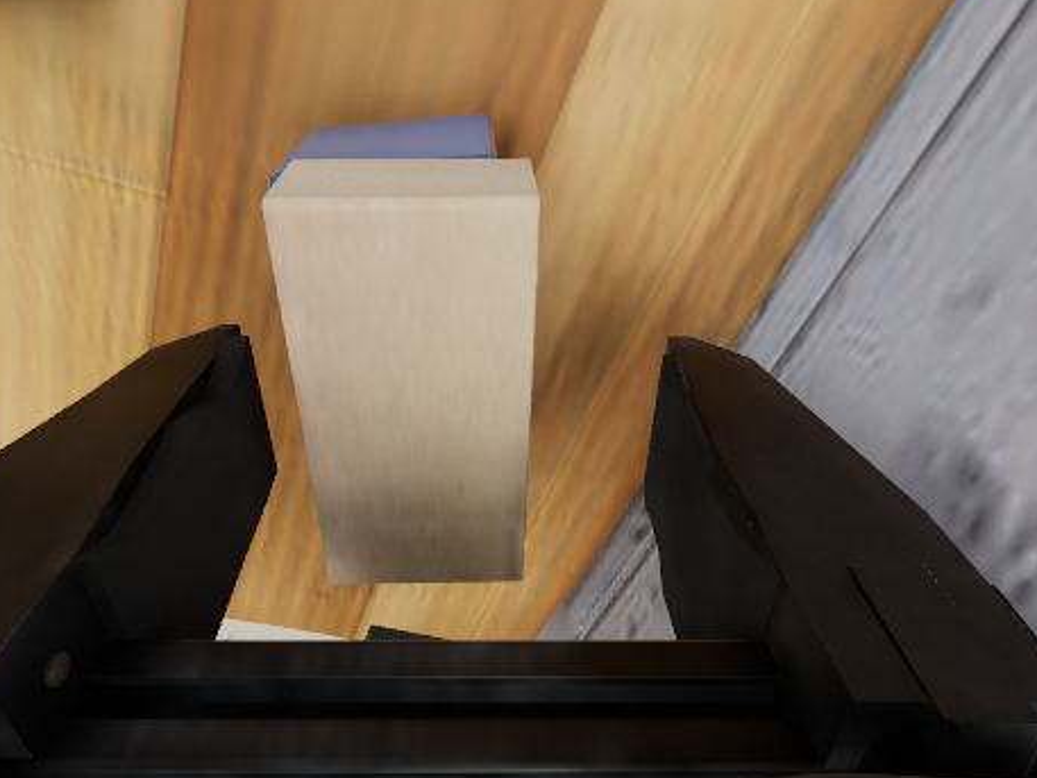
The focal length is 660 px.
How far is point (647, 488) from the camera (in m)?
0.089
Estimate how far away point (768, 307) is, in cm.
12.4
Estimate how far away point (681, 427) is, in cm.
7.3
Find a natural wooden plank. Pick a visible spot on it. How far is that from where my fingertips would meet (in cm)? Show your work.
Where the fingertips would meet: pixel (459, 406), depth ≈ 8.8 cm
Natural wooden plank: pixel (398, 445), depth ≈ 8.5 cm
Ahead = object depth - fingertip depth = 8.5 - 8.8 = -0.3 cm
Right of the fingertips ≈ -0.8 cm
Down from the fingertips ≈ 0.5 cm
Total distance = sqrt(ahead^2 + right^2 + down^2) = sqrt((-0.3)^2 + (-0.8)^2 + 0.5^2) = 1.0 cm
